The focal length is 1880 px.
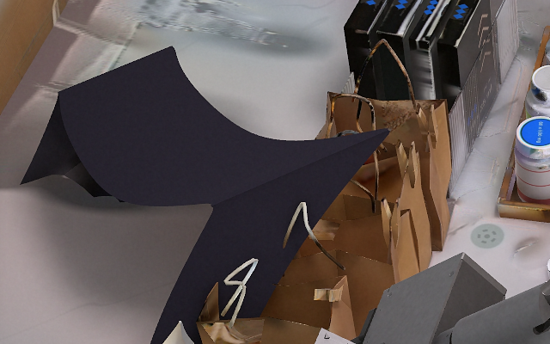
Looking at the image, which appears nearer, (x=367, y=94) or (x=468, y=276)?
(x=468, y=276)

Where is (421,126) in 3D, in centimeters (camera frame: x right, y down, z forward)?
(14.5, -4.5, 186.8)

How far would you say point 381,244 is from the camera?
1834 millimetres

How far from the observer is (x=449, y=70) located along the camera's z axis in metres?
1.958

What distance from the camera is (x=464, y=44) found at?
1.953 meters

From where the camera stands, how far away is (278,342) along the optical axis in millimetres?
1757

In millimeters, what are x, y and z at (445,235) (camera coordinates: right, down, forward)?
(179, 66, 1969)

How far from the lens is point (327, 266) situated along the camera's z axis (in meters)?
1.782

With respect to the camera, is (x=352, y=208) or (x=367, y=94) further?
(x=367, y=94)

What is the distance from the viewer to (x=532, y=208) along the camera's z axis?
195.3cm

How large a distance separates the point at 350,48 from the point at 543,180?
24.7 centimetres

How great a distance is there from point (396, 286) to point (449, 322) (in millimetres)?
85

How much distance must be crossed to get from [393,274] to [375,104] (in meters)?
0.222

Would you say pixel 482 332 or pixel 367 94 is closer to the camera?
pixel 482 332

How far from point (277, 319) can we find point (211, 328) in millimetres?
64

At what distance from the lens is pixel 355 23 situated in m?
1.975

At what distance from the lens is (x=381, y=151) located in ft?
6.153
